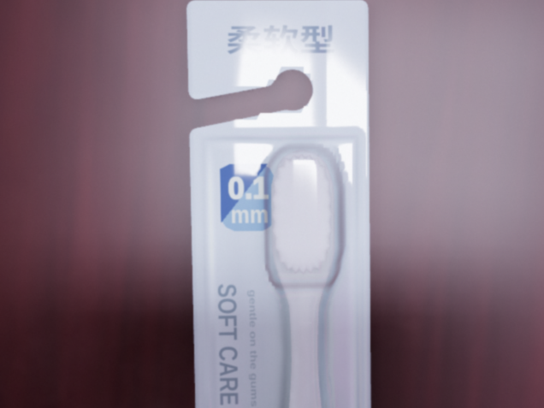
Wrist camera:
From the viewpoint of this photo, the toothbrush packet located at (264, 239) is 0.183 metres away.
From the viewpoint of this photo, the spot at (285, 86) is 0.187 metres away.
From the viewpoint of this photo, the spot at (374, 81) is 0.186 metres away.
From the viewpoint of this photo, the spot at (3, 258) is 0.192 metres away.
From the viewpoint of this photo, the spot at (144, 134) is 0.189 metres away.
